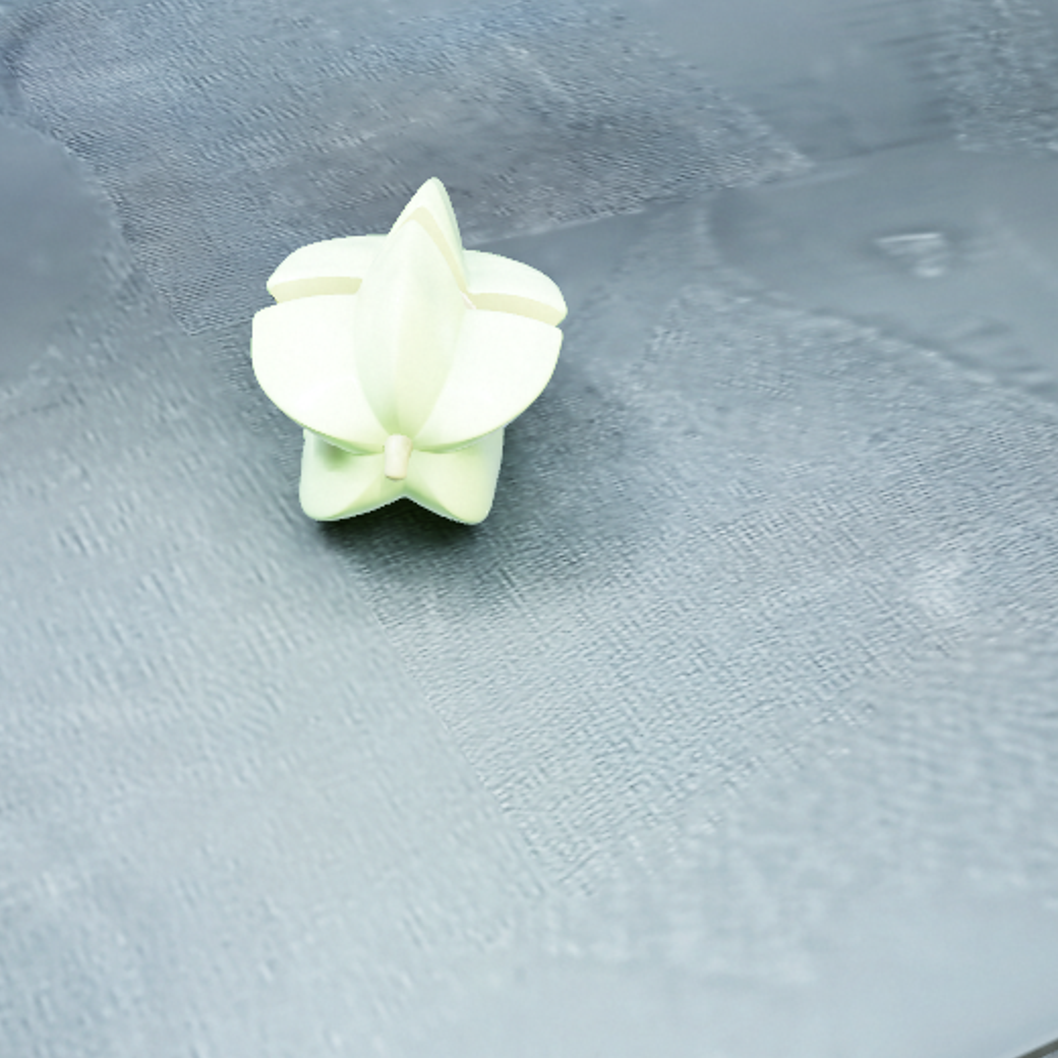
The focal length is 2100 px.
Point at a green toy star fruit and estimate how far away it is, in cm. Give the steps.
Pixel: (373, 420)
Opposite edges: (278, 305), (498, 471)
Size in the image = √((498 − 278)² + (471 − 305)²) = 276 px
Real size ≈ 4.5 cm
Depth = focal length × real size / size in the image = 2100 × 4.5 / 276 = 34.2 cm
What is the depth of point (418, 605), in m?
0.335
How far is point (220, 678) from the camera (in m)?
0.320
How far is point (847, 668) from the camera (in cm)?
33.1
